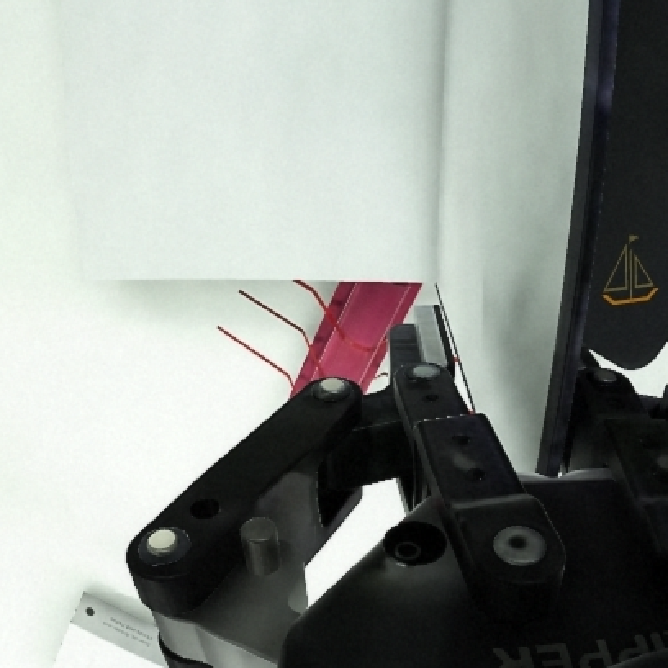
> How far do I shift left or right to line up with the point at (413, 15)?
left 9 millimeters
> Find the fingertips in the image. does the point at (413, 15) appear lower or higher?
higher
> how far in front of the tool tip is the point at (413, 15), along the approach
136 millimeters
